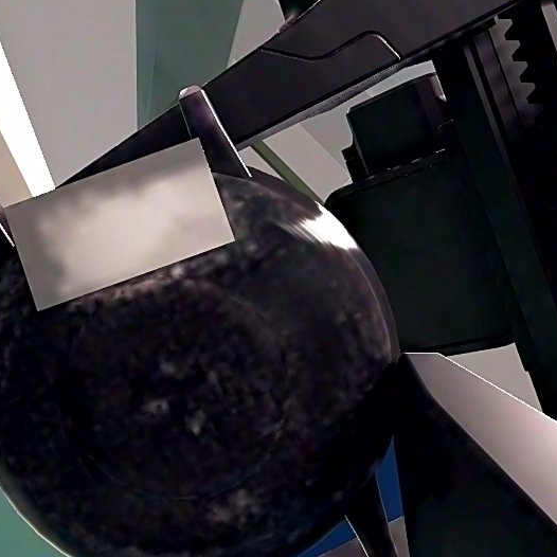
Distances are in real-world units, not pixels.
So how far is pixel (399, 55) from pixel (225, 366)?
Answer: 6.0 centimeters
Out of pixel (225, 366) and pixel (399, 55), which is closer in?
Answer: pixel (225, 366)
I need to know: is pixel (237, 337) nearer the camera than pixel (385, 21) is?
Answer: yes
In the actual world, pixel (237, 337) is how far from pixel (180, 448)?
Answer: 1.2 centimeters
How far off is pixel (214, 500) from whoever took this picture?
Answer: 8.7 centimeters
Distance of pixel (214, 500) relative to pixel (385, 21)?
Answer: 7.2 centimeters
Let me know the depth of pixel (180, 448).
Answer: 8.6 centimeters
